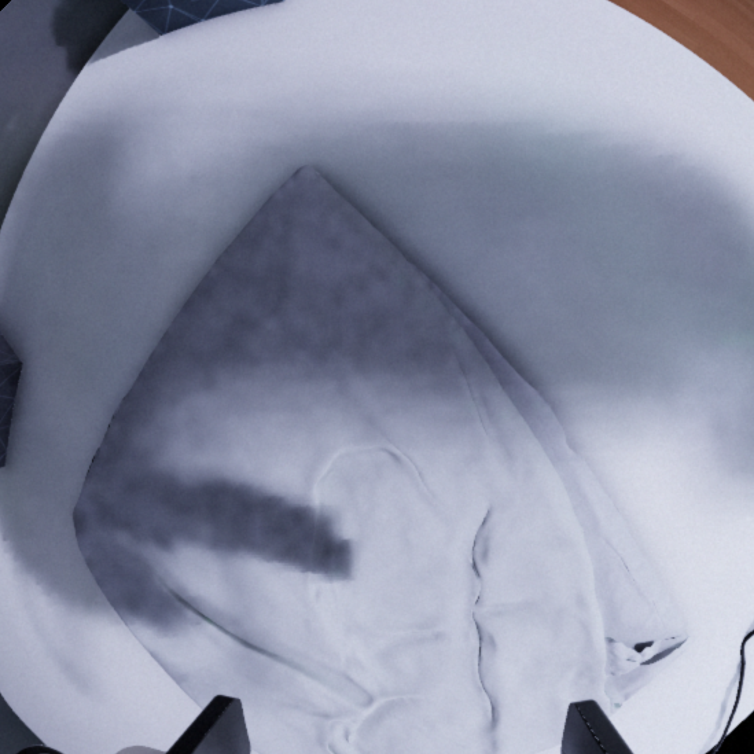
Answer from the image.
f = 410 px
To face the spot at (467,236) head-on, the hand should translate 3 centimeters to the right and 18 centimeters up.
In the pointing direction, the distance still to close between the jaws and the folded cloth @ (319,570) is 9 centimeters.
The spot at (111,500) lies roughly 21 centimeters from the fingertips.
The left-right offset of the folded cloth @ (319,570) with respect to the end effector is 4 centimeters to the left.
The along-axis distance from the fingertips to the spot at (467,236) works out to 6 centimeters.
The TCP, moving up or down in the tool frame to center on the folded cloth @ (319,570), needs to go 2 centimeters up.
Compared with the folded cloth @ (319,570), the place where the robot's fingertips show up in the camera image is lower.
